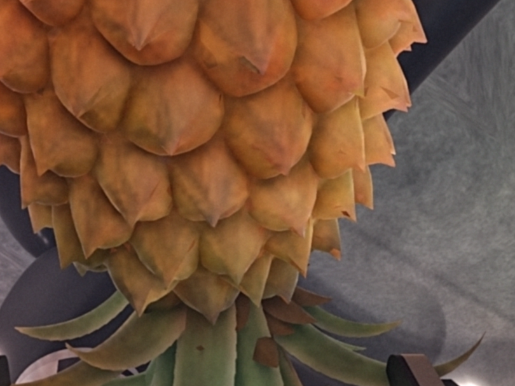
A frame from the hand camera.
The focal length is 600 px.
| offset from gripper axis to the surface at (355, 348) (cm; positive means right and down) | (5.1, 2.1) |
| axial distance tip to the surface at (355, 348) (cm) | 3.6 |
